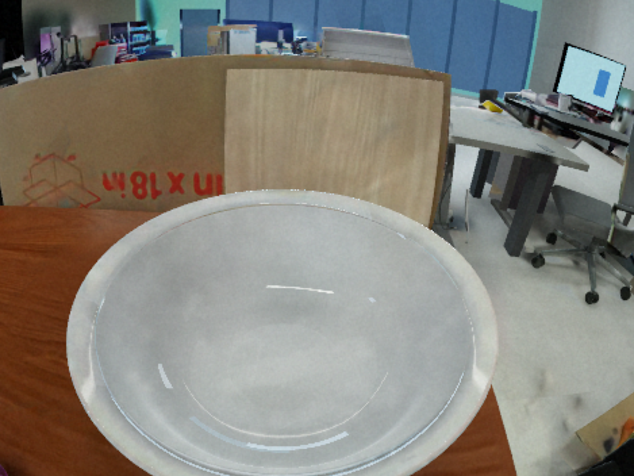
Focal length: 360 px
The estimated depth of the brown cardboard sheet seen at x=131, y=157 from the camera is 35.5 centimeters.
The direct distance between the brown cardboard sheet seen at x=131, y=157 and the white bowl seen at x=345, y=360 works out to 31.5 centimeters.
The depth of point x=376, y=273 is 23.2 centimeters.
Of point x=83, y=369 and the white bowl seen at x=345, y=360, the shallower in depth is point x=83, y=369.
